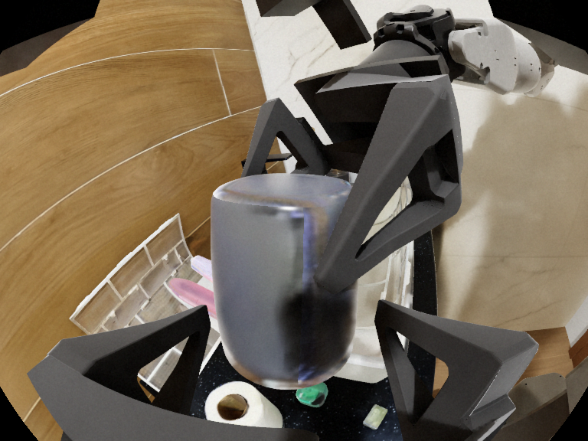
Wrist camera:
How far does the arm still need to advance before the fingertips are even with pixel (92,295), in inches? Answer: about 4.4 inches
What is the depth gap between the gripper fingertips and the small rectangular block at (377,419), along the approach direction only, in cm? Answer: about 5.1 centimeters
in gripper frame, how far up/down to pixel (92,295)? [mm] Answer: 94 millimeters down
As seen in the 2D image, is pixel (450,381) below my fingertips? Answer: yes
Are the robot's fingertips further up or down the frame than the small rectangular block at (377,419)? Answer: up
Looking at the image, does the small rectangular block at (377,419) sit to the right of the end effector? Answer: yes
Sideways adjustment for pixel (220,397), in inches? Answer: 3.5 inches left
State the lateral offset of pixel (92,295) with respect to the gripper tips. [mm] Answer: 297 millimeters left
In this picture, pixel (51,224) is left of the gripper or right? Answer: left
